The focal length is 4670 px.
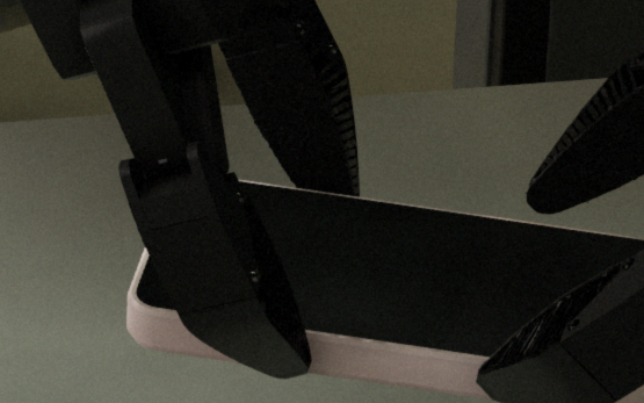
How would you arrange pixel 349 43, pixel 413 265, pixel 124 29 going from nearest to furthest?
pixel 124 29
pixel 413 265
pixel 349 43

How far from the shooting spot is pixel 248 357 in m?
1.432

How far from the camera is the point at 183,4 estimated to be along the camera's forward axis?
1379 millimetres

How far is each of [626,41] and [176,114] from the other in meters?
0.648

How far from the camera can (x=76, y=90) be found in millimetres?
2992

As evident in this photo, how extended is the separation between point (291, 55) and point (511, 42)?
53.2 centimetres

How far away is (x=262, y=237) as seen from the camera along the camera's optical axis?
1415 mm

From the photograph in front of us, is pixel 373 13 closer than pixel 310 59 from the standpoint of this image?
No

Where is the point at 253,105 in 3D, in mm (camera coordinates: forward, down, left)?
(1495, -31, 22)

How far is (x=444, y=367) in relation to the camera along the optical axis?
144.1 centimetres

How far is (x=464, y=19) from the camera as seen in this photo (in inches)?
81.60

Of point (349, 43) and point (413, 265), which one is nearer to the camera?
point (413, 265)

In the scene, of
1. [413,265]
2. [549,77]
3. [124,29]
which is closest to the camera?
[124,29]

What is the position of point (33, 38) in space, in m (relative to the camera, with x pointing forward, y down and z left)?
(3.036, -0.106, 0.188)

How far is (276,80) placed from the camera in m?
1.488

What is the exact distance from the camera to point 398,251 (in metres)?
1.480

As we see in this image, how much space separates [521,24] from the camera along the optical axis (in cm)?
200.0

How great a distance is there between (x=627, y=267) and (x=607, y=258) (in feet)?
0.330

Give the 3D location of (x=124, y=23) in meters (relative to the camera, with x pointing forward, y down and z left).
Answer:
(1.375, -0.052, 0.058)

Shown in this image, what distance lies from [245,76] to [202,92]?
0.289ft

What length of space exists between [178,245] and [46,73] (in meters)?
1.616

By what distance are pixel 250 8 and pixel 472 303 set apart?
0.117 meters

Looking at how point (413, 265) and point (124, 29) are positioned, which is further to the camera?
point (413, 265)
